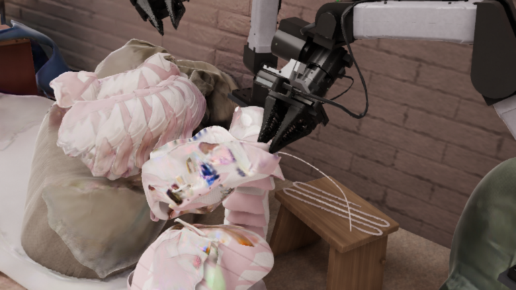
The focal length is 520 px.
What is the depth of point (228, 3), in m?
1.657
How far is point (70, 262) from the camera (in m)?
1.172
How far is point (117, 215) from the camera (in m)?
1.152
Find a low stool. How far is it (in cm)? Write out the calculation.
Position in the image: (349, 255)
Edges: (280, 203), (384, 268)
Size in pixels = √((384 − 280)² + (268 − 203)²) = 123 px
Real size ≈ 29.4 cm
Depth = focal length × real size ÷ size in pixels = 520 × 29.4 ÷ 123 = 124.3 cm
